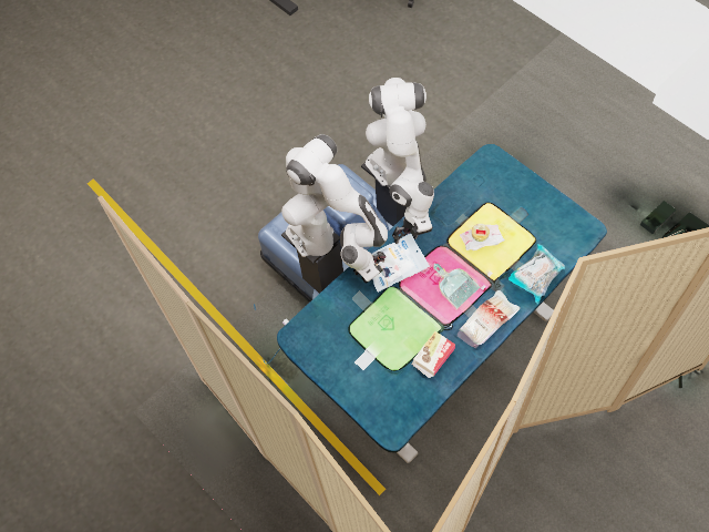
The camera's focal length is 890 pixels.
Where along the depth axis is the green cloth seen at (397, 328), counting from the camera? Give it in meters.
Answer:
3.68m.
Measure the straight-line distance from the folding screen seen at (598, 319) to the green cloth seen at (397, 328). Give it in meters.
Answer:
0.87m.
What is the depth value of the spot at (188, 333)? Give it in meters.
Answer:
3.34m.
